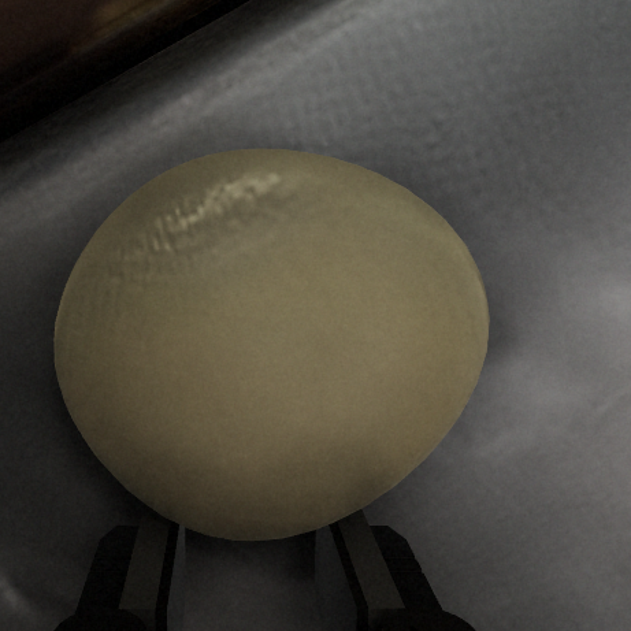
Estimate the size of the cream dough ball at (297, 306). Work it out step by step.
Real size: about 6.1 cm
Edges: (121, 483), (411, 193)
Apparent size = sqrt((411 - 121)^2 + (483 - 193)^2) = 410 px
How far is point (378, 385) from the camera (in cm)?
10.8
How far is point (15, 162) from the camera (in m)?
0.145
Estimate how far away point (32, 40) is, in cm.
14.4
